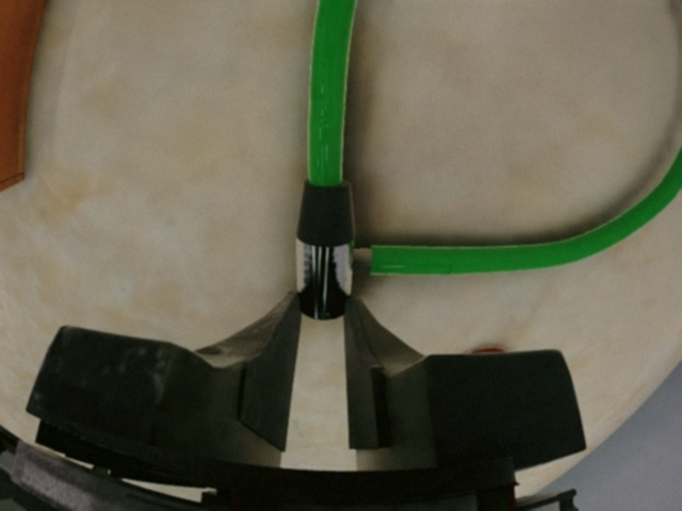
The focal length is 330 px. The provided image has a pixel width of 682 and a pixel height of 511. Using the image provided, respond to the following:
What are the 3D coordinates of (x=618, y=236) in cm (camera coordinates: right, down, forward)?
(13.8, -0.9, 12.5)

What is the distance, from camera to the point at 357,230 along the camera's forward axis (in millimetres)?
141

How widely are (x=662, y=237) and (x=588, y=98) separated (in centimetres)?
11.8

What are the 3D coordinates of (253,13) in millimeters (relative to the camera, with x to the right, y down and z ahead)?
(-33, -90, 98)

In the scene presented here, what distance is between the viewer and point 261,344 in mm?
84

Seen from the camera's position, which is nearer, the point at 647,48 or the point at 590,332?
the point at 647,48

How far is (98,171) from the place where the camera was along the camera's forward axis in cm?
12.3

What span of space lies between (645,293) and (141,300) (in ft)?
1.061

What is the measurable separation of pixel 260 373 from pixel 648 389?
0.400 metres

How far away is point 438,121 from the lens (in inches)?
4.70

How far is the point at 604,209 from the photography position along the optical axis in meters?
0.136

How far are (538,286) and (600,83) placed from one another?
0.362 ft

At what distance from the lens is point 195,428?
0.039 meters

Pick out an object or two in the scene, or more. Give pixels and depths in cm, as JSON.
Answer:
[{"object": "green cable lock", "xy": [321, 265], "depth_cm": 12.2}]

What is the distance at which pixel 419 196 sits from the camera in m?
0.134

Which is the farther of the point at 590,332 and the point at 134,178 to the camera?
the point at 590,332

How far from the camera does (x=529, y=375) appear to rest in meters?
0.034

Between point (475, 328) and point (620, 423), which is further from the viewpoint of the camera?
point (620, 423)
